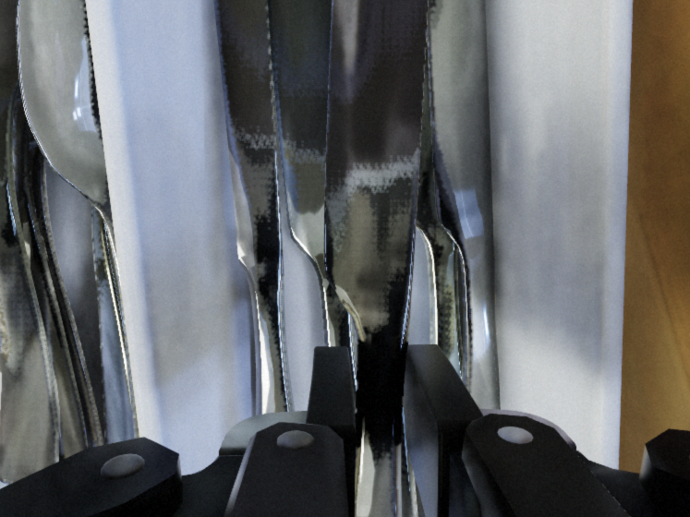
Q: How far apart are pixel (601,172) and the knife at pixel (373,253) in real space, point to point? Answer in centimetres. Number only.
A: 5
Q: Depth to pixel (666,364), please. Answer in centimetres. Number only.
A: 13
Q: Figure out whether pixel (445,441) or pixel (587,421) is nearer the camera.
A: pixel (445,441)
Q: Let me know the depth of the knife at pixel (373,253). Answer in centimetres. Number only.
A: 10
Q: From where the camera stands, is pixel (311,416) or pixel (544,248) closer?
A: pixel (311,416)
